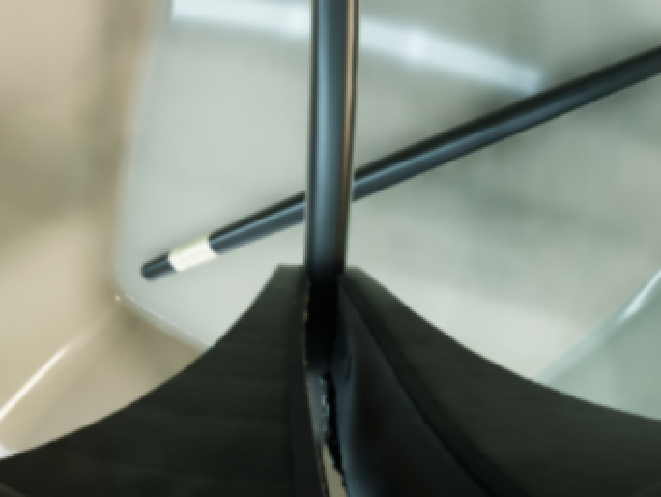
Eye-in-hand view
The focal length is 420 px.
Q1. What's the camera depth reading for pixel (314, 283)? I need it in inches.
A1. 2.7 in

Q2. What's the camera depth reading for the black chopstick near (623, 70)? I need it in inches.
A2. 2.8 in

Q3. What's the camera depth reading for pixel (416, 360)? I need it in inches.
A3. 1.6 in

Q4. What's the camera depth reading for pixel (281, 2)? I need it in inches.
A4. 3.3 in

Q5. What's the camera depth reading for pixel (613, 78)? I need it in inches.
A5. 2.9 in

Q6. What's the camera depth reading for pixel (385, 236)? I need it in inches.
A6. 4.7 in

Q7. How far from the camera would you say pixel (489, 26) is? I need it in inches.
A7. 3.1 in

